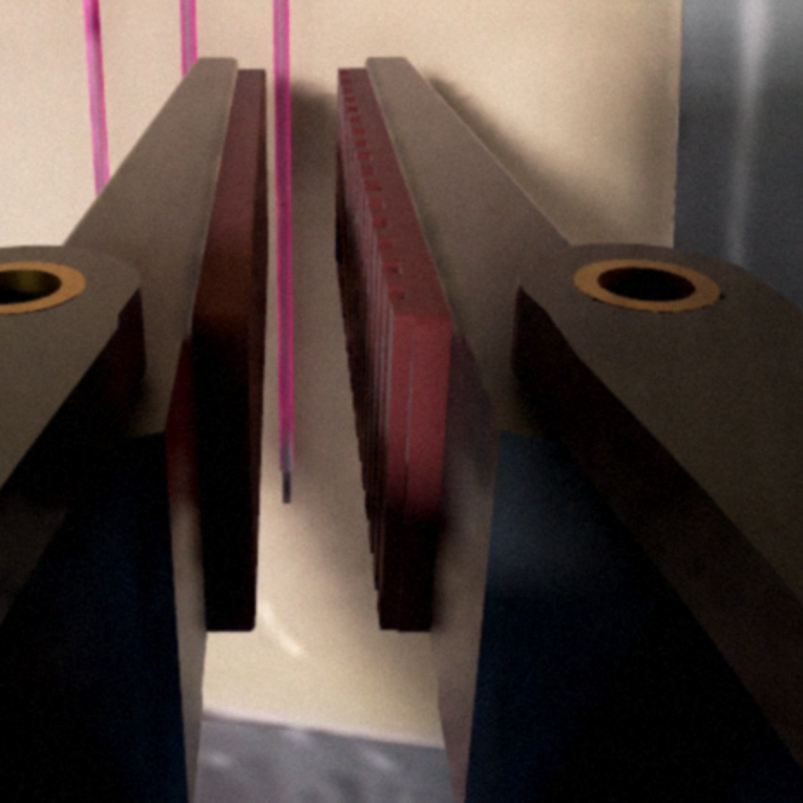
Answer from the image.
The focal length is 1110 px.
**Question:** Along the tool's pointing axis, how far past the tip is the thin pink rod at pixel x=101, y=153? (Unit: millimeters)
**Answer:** I'd say 35 millimeters.

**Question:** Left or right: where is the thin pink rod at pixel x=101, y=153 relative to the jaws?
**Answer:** Pretty sure it's left.

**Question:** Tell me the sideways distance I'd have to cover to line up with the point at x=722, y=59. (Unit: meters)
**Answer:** 0.050 meters right, approximately.

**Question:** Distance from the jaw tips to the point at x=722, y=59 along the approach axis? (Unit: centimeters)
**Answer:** Close to 1.4 centimeters.

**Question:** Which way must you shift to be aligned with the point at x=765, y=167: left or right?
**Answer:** Right, judging by the image.

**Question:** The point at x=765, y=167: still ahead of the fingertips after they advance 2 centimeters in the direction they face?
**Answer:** No

